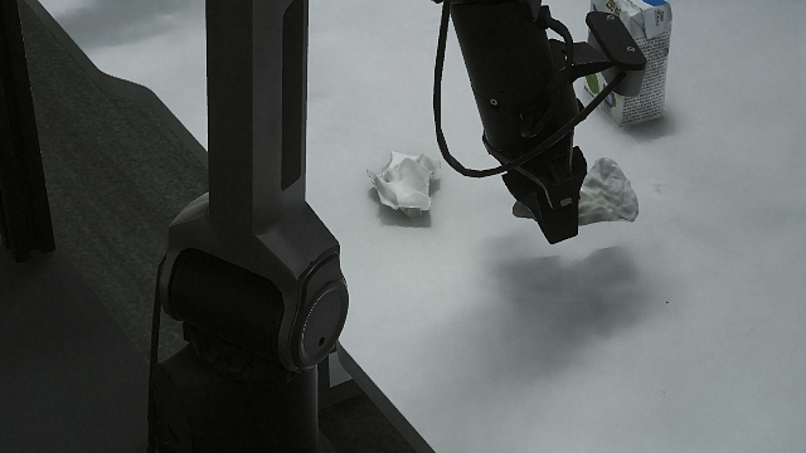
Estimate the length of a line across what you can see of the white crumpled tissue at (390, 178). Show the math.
Real span: about 4.9 cm
Edges: (366, 172), (429, 188)
Span in the image = sqrt((429 - 366)^2 + (188 - 172)^2) = 65 px
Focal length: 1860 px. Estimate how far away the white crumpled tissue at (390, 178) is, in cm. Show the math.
Depth = focal length * real span / span in the image = 1860 * 4.9 / 65 = 140.2 cm
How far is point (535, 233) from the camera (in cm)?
137.1
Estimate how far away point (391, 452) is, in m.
2.260
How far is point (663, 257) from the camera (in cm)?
134.7
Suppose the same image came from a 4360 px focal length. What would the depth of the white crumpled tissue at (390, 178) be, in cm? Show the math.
Depth = focal length * real span / span in the image = 4360 * 4.9 / 65 = 328.7 cm
